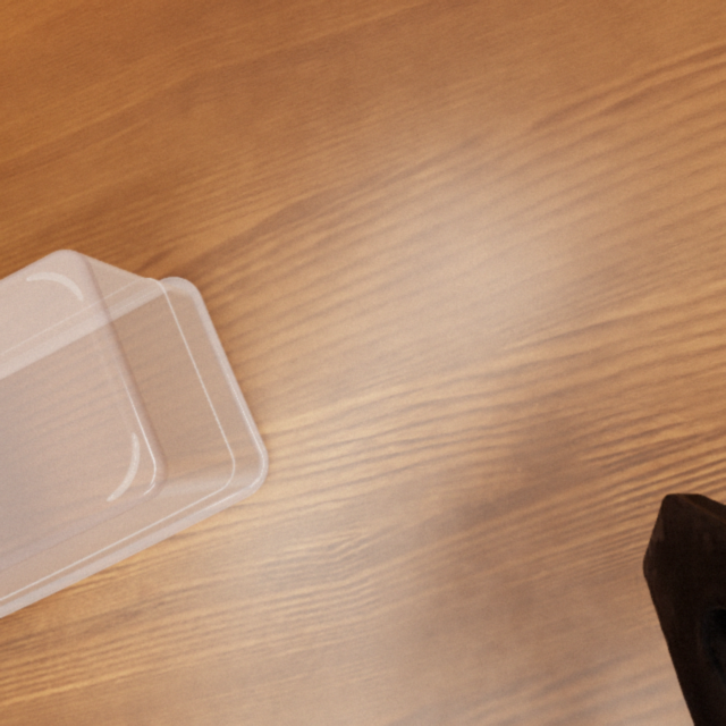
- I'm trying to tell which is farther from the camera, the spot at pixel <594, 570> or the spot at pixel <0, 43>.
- The spot at pixel <0, 43>
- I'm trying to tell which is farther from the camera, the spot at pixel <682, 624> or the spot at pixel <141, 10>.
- The spot at pixel <141, 10>
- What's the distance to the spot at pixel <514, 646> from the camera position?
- 29 cm
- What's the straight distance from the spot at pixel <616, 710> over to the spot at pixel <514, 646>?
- 6 cm
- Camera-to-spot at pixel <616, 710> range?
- 28 cm
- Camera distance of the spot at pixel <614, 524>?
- 29 cm
